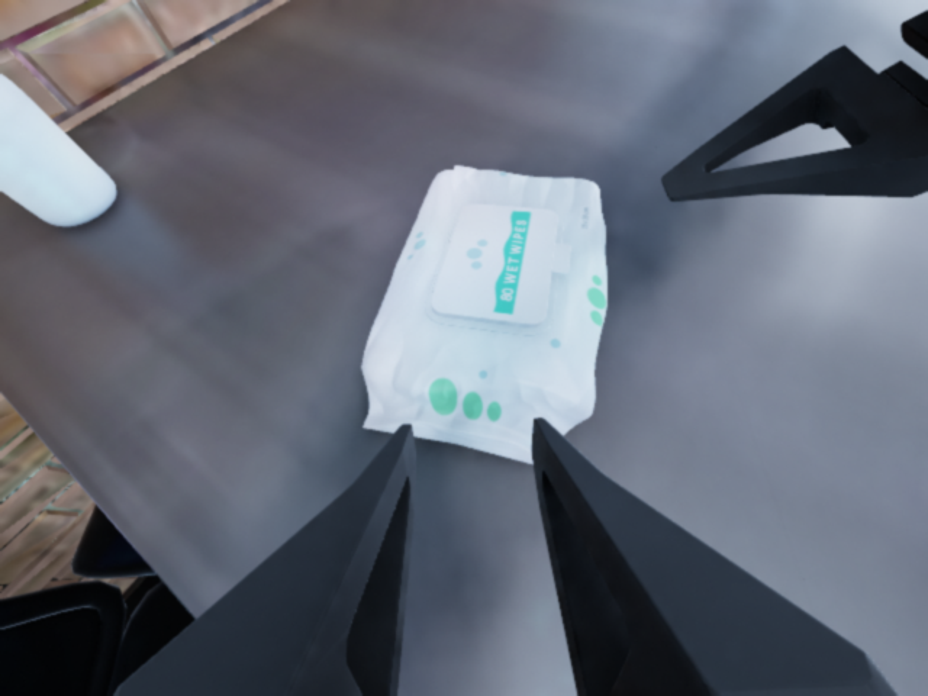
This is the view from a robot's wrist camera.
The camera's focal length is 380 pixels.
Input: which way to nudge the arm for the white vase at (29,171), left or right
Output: left
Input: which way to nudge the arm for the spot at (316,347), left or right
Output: left
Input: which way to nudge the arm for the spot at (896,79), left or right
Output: right
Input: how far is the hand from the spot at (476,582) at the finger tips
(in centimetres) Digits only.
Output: 11.3
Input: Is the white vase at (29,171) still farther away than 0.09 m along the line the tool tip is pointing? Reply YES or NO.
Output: YES
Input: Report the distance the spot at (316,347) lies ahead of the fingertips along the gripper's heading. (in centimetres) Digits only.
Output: 13.4
